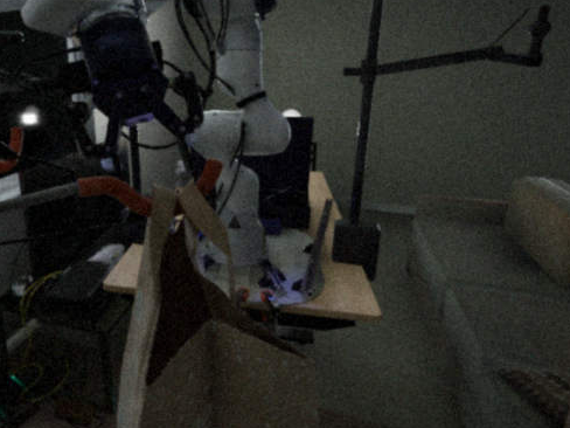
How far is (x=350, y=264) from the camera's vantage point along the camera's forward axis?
1.203m

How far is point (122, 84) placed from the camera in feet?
1.175

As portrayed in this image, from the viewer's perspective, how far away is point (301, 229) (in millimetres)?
1396

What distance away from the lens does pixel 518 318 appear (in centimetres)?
200.1

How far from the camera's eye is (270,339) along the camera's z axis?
29.4cm

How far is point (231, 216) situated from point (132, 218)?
1.473ft

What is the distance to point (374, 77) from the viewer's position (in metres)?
1.024

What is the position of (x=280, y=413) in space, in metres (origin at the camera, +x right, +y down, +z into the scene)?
(-0.012, 0.134, 0.297)

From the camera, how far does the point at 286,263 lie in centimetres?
115.5

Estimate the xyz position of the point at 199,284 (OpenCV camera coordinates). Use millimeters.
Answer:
(-130, 94, 536)

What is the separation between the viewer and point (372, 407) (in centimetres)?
205.7

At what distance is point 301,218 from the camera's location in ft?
4.471

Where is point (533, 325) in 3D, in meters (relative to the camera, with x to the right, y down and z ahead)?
(0.937, 0.421, 1.967)
